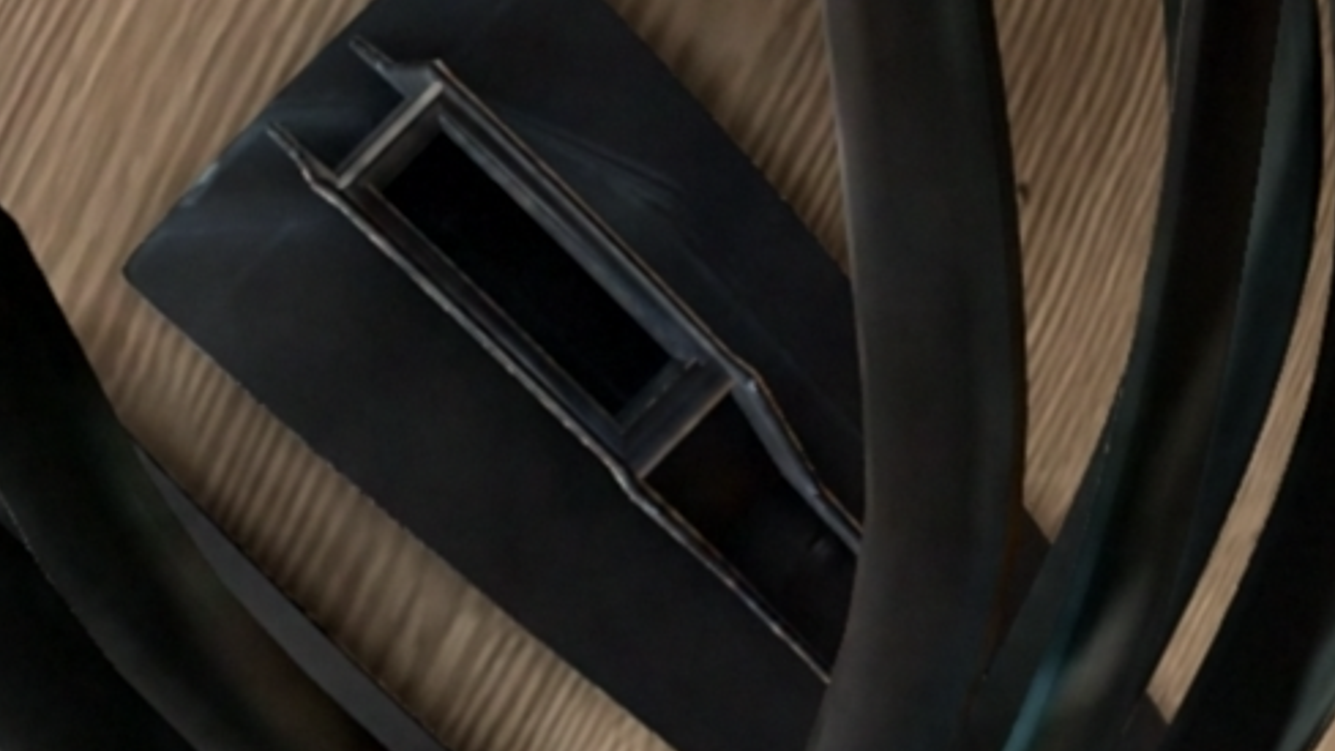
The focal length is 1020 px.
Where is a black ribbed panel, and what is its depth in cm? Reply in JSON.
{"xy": [664, 430], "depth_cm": 15.8}
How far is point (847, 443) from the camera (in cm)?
22.3
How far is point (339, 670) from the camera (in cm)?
22.3
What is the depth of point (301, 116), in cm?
20.9
